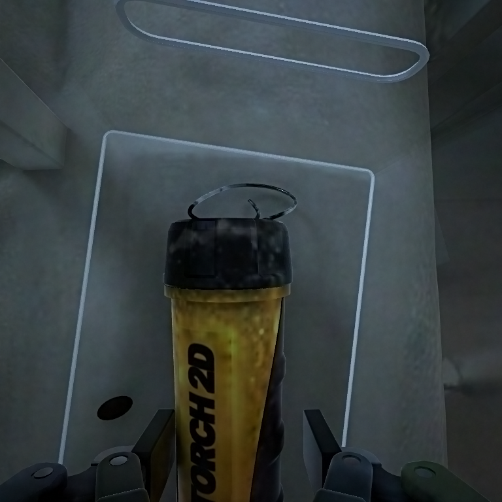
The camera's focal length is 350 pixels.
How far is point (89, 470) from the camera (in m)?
0.107
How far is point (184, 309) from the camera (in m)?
0.126
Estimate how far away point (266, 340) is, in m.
0.127
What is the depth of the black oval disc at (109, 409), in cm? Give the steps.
Physical size ≈ 1.7 cm
Endpoints: (98, 416), (131, 399)
Size in the image = √((131 - 98)² + (416 - 399)²) = 37 px
Distance from the camera = focal length · physical size / size in the image = 350 · 1.7 / 37 = 16.1 cm
